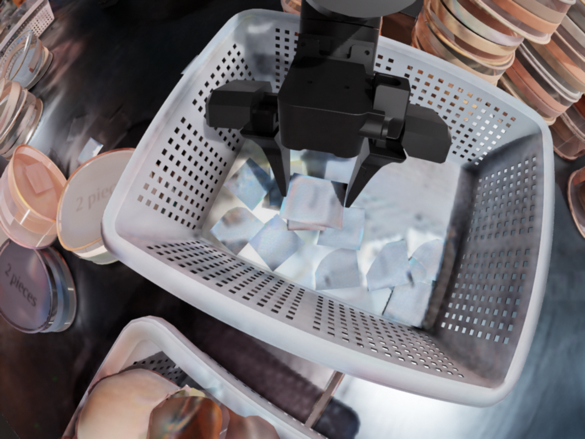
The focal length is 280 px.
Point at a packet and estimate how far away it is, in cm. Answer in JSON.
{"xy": [391, 258], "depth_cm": 30.3}
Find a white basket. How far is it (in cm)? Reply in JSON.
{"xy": [402, 207], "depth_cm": 31.9}
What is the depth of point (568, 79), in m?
0.194
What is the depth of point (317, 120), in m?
0.130
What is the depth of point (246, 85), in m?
0.202
